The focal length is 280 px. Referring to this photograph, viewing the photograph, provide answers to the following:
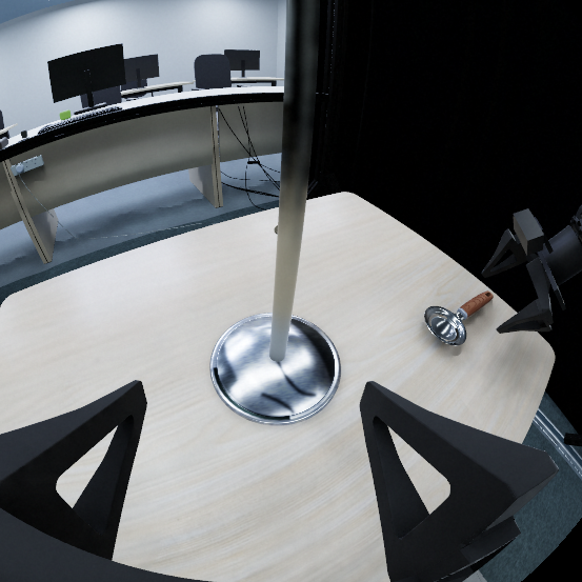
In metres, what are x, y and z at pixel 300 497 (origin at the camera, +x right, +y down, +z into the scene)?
(0.015, 0.190, 0.212)

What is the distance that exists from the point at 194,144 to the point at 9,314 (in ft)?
4.649

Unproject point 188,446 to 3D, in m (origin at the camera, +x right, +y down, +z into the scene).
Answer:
(-0.094, 0.154, 0.233)

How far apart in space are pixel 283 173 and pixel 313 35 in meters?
0.083

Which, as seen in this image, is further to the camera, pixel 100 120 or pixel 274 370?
pixel 100 120

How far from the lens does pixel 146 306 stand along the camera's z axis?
1.148 feet

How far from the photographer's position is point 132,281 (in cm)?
38.0

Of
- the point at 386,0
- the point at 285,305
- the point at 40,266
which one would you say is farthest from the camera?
the point at 40,266

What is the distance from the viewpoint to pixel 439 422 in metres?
0.066

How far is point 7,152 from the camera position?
0.503 m

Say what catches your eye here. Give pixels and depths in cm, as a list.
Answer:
- steel utensil stand (294, 365): 29.4 cm

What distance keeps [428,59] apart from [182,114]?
50.51 inches

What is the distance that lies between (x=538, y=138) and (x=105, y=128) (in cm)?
192.5

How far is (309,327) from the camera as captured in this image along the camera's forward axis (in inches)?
13.69

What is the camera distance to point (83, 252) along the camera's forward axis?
53.02 inches

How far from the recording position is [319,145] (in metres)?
1.326

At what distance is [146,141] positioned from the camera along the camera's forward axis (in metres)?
1.214

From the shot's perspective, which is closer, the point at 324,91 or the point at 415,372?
the point at 415,372
